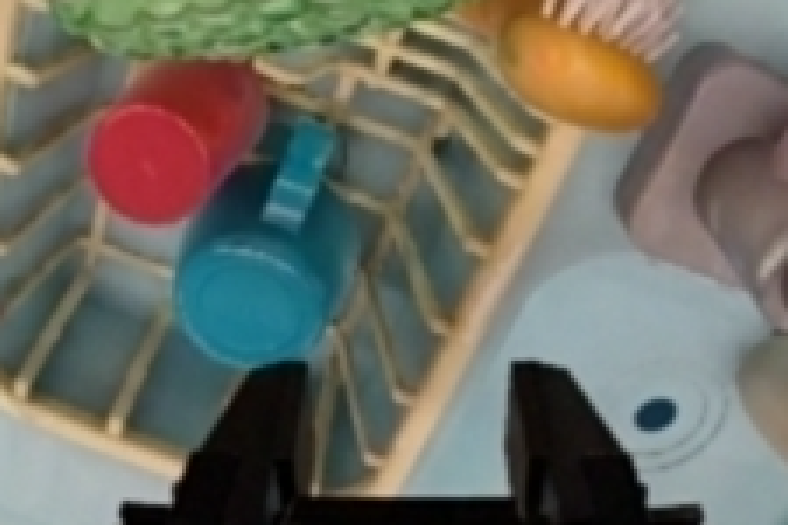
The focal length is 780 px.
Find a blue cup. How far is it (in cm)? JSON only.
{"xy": [250, 288], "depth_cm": 21.0}
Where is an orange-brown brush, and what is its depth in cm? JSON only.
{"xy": [520, 15], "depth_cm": 13.8}
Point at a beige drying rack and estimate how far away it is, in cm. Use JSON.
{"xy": [523, 218], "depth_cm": 18.3}
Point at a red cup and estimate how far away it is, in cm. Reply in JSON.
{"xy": [190, 141], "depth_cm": 18.0}
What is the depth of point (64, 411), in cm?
21.1
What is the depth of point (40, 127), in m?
0.198
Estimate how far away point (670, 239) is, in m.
0.175
